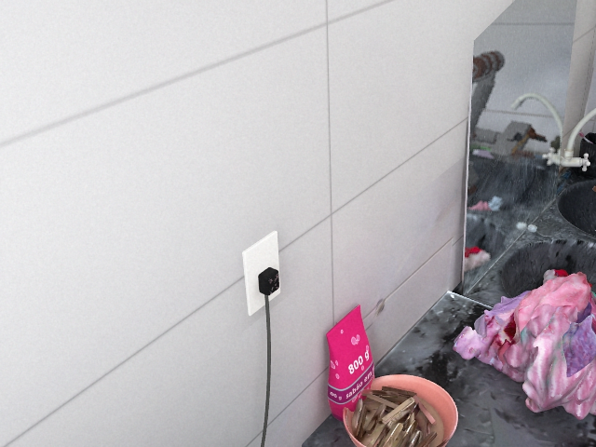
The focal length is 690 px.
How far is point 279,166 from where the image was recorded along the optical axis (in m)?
1.008

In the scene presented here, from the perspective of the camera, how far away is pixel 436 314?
1.648 m

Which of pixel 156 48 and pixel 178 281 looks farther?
pixel 178 281

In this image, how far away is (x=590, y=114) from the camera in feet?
6.838

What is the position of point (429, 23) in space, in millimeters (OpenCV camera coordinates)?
(244, -370, 1268)

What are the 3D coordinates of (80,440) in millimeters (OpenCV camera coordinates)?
(-263, 263, 828)

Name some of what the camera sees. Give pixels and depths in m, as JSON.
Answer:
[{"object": "wall mirror", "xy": [514, 82], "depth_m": 1.688}, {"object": "salmon-pink container", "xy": [445, 413], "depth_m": 1.302}, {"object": "pink detergent bag", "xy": [355, 372], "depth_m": 1.298}, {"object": "pink garment", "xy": [570, 290], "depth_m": 1.416}, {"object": "white tap", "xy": [563, 162], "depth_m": 2.169}]

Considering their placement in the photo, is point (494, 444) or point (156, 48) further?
point (494, 444)

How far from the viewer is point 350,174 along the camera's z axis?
118.1 centimetres

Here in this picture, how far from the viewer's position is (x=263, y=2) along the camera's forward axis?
88.3 centimetres

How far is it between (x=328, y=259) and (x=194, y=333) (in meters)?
0.328

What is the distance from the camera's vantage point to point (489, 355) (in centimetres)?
148.3

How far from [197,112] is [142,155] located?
9.6cm

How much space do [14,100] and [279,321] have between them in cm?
60.3

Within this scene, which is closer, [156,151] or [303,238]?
[156,151]

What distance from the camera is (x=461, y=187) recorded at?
5.298 feet

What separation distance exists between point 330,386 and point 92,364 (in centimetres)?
58.5

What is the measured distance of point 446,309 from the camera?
5.458 feet
